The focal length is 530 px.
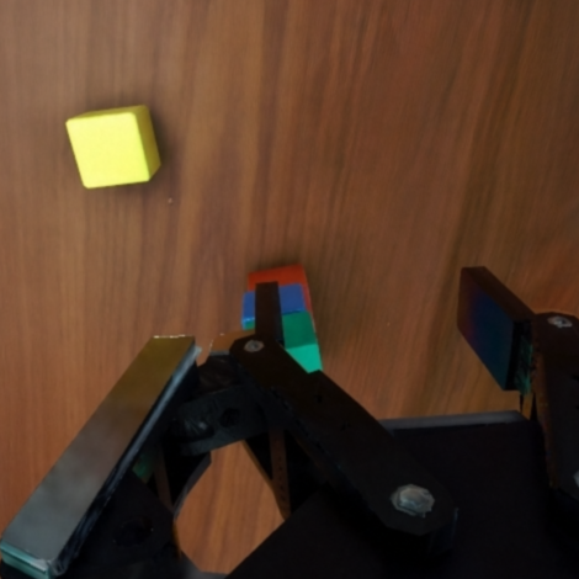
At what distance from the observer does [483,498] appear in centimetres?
8.0

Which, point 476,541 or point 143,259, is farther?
point 143,259

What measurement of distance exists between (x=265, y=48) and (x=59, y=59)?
9.1 centimetres

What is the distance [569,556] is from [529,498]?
10 millimetres

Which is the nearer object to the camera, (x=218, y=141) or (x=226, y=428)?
(x=226, y=428)

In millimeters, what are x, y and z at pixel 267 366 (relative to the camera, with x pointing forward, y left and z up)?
(112, 5, -16)

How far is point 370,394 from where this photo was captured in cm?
31.6

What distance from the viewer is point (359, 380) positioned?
311 mm

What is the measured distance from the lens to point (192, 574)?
78mm

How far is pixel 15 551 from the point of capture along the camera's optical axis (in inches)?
2.72

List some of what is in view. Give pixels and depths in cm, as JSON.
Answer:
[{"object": "yellow block", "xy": [96, 144], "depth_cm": 21.9}]

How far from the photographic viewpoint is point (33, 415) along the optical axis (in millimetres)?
307

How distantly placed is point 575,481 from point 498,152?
0.721ft

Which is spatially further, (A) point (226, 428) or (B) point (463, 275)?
(B) point (463, 275)

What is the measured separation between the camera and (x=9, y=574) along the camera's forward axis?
69 mm

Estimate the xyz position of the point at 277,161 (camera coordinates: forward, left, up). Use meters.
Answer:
(0.257, 0.006, 0.062)

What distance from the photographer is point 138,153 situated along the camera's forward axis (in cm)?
22.2

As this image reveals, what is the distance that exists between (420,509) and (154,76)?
22.3cm
